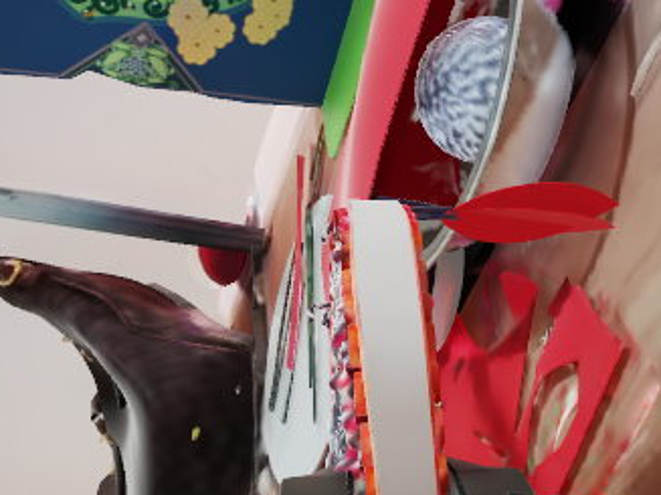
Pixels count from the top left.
Should the TCP slide left or right to align with the red paper cutouts @ (x=467, y=380)?

In the photo, the red paper cutouts @ (x=467, y=380) is found to the right of the gripper.

What is the red card sheet @ (x=395, y=31)'s position relative to the fingertips, in the tool frame? A rough figure will do.

Seen from the gripper's frame, the fingertips reach the red card sheet @ (x=395, y=31) by moving 1 inch to the right, 5 inches up and 9 inches forward.

How much more must the gripper move forward for its fingers to be level with the red paper cutouts @ (x=467, y=380)? A rough figure will do.

Counting only the direction the gripper points, the red paper cutouts @ (x=467, y=380) is ahead of the jaw tips by 9 inches.

